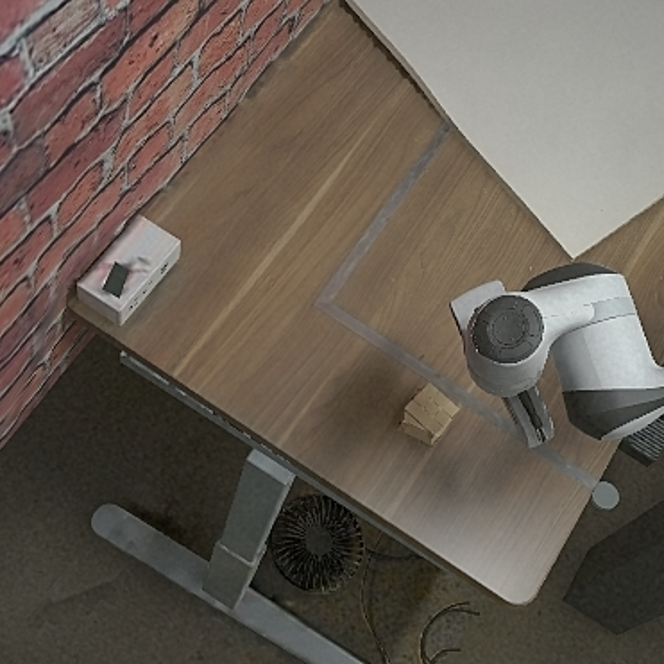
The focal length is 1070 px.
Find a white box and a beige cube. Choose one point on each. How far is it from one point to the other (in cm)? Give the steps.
White box: pixel (117, 290), depth ≈ 142.5 cm
Beige cube: pixel (425, 428), depth ≈ 142.5 cm
Difference in the image plane ≈ 44.8 cm
Depth difference = 142.5 - 142.5 = 0.0 cm
Distance = √(difference in the image plane² + depth difference²) = √(44.8² + 0.0²) = 44.8 cm
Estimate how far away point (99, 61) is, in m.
1.153
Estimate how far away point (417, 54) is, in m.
1.690
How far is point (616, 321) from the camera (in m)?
1.077
